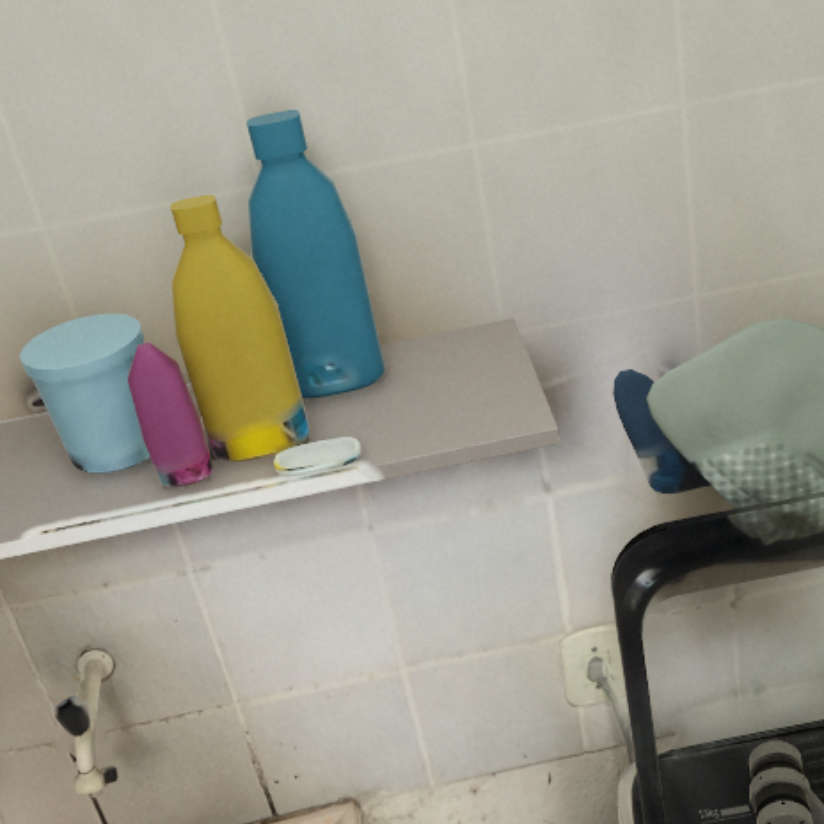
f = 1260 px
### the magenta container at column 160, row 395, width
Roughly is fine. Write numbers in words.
five centimetres

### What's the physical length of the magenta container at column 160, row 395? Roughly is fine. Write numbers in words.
thirteen centimetres

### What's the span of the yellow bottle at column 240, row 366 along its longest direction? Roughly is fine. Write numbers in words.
twenty-four centimetres

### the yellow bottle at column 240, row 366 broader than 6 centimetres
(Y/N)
Y

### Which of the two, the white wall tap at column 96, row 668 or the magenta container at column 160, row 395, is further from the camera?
the white wall tap

